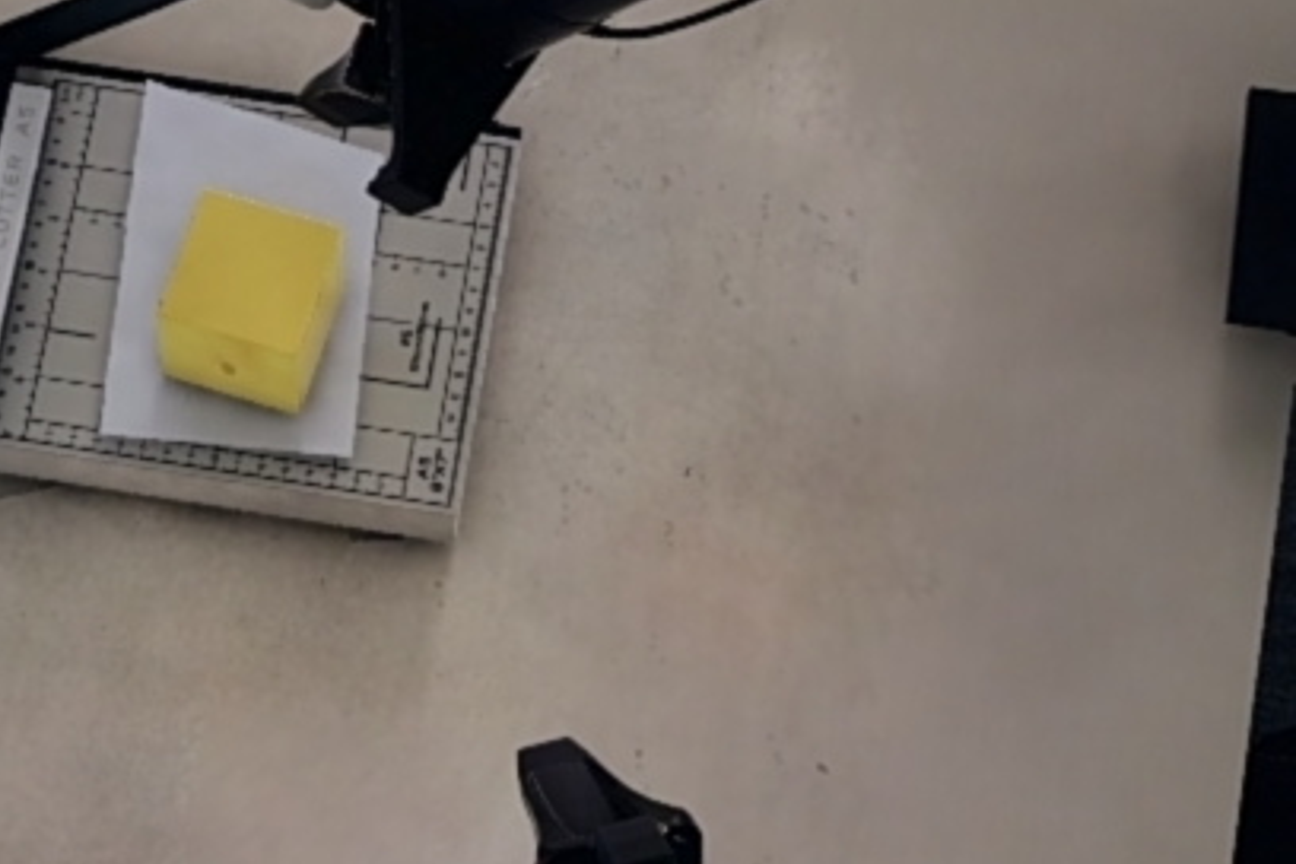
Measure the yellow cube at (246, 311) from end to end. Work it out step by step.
Real size: about 8.2 cm
Opposite edges: (220, 390), (280, 209)
Size in the image = sqrt((280 - 220)^2 + (390 - 209)^2) = 191 px
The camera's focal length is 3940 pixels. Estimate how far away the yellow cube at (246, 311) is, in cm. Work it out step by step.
Distance = focal length * real size / size in the image = 3940 * 8.2 / 191 = 169.2 cm
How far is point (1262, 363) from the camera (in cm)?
169.3
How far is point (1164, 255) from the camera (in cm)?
171.1
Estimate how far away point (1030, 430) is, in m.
1.682
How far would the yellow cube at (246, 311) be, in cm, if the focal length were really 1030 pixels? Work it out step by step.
Distance = focal length * real size / size in the image = 1030 * 8.2 / 191 = 44.2 cm
